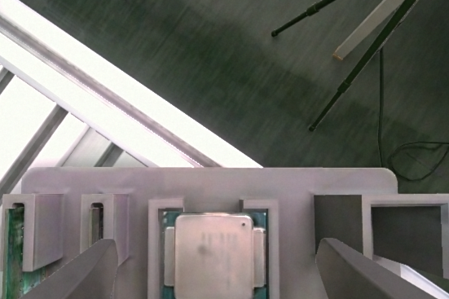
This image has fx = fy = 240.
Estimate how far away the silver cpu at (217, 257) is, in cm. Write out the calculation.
True size ≈ 5.2 cm
Opposite edges: (161, 257), (265, 257)
Size in pixels = 265 − 161 = 104 px
Depth = focal length × true size / size in pixels = 240 × 5.2 / 104 = 12.0 cm
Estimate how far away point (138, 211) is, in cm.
13.4
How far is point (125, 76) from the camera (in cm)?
14.5
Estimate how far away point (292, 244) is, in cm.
13.3
